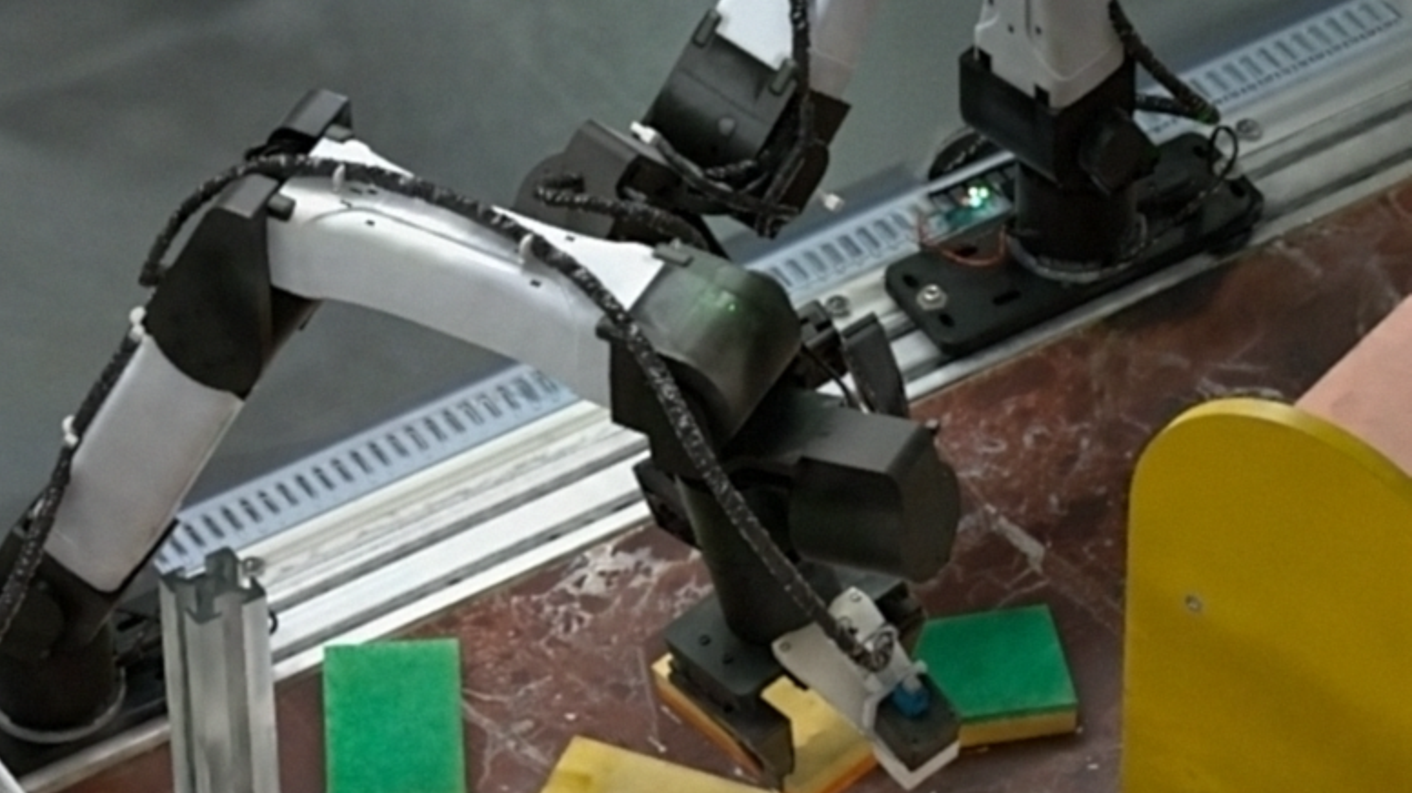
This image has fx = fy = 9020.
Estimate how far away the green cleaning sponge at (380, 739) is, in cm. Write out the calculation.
True span ≈ 6.7 cm
Edge pixels: (325, 742), (461, 736)
Apparent span = sqrt((461 - 325)^2 + (742 - 736)^2) = 136 px
Depth = focal length * true span / apparent span = 9020 * 6.7 / 136 = 444.4 cm
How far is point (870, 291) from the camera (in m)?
4.701
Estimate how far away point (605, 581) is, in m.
4.574
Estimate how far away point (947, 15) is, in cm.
484.0
